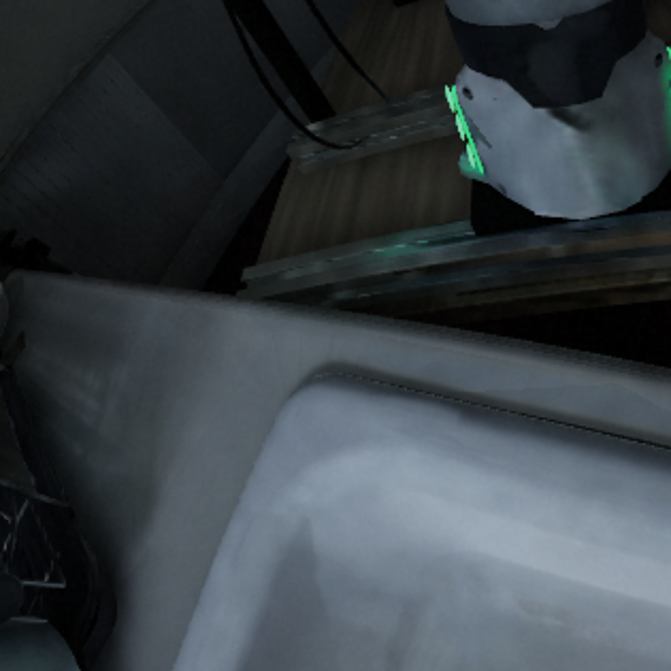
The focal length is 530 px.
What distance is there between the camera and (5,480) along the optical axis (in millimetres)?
300

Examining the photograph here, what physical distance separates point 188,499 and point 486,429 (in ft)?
0.663

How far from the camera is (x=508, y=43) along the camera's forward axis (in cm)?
24.0

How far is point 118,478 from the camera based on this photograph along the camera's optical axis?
14.86 inches

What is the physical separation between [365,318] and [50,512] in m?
0.293

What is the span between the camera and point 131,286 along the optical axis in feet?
1.680

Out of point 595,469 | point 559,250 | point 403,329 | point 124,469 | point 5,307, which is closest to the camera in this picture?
point 595,469

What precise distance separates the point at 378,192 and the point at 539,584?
15.06 inches

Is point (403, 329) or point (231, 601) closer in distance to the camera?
point (231, 601)

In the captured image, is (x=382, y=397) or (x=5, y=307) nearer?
(x=382, y=397)

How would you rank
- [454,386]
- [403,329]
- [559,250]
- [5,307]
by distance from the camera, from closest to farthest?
[454,386] → [403,329] → [559,250] → [5,307]

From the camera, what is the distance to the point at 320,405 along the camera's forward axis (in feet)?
0.944

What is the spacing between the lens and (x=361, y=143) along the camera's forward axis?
55.0cm

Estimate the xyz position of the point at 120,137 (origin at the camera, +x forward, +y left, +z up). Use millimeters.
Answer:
(1705, 777, 695)

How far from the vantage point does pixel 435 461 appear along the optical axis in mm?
239

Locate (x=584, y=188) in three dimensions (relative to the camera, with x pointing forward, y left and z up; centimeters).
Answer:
(30.2, -15.4, 9.7)

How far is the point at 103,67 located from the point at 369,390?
71.78 inches

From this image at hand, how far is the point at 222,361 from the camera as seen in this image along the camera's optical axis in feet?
1.231

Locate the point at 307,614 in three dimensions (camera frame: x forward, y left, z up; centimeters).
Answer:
(28.4, 2.2, -16.3)

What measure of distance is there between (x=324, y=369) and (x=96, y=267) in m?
1.666

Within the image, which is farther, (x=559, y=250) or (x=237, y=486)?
(x=559, y=250)

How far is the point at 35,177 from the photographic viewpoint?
1.503 m

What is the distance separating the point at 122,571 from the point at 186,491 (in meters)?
0.081
